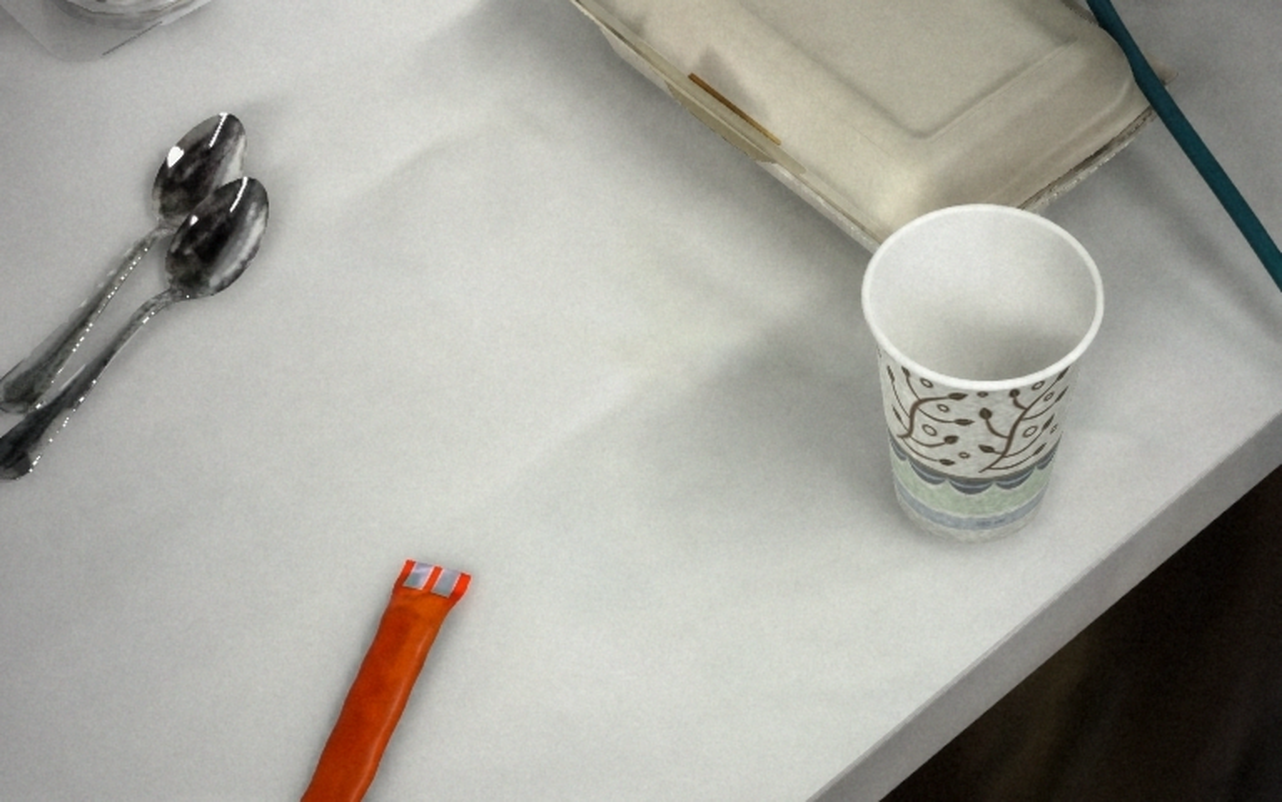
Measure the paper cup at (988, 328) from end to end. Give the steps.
Physical size: about 12.9 cm
Endpoints: (966, 205), (1024, 527)
Size in pixels = sqrt((1024 - 966)^2 + (527 - 205)^2) = 327 px
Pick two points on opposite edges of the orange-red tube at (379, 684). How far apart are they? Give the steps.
Physical size: about 2.2 cm
Endpoints: (357, 674), (408, 699)
Size in pixels = sqrt((408 - 357)^2 + (699 - 674)^2) = 57 px
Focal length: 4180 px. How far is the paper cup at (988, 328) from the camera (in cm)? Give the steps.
Distance = focal length * physical size / size in pixels = 4180 * 12.9 / 327 = 164.9 cm
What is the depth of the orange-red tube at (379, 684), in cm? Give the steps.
Distance = focal length * physical size / size in pixels = 4180 * 2.2 / 57 = 161.3 cm
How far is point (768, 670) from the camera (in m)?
1.569
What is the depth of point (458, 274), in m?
1.698
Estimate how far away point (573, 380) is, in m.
1.661
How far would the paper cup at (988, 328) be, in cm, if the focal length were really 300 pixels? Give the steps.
Distance = focal length * physical size / size in pixels = 300 * 12.9 / 327 = 11.8 cm
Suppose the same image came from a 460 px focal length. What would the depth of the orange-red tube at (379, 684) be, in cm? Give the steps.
Distance = focal length * physical size / size in pixels = 460 * 2.2 / 57 = 17.8 cm
